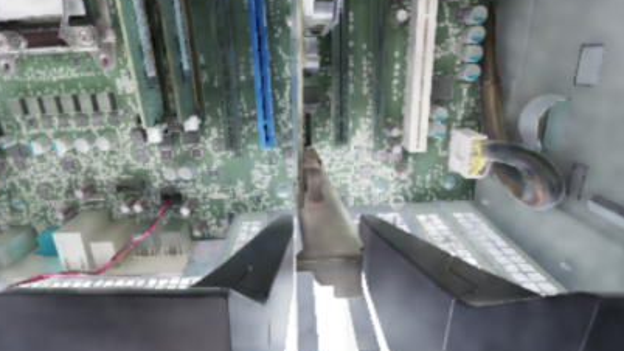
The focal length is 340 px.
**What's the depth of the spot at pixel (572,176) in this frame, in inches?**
5.8 inches

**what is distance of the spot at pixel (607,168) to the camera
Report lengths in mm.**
131 millimetres

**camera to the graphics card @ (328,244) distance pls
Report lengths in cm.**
10.3 centimetres

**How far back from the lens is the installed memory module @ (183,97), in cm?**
16.5 centimetres

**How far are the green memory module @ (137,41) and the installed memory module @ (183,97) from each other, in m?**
0.033 metres

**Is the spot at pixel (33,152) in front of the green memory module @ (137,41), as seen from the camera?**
no

